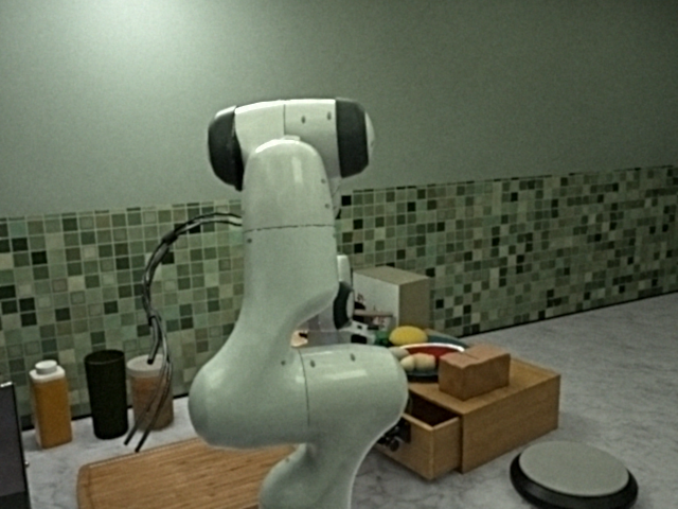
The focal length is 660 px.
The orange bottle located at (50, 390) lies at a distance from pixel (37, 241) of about 1.0ft.
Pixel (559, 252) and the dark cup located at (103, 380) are 4.8ft apart.
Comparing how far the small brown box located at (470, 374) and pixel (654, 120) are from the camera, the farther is pixel (654, 120).
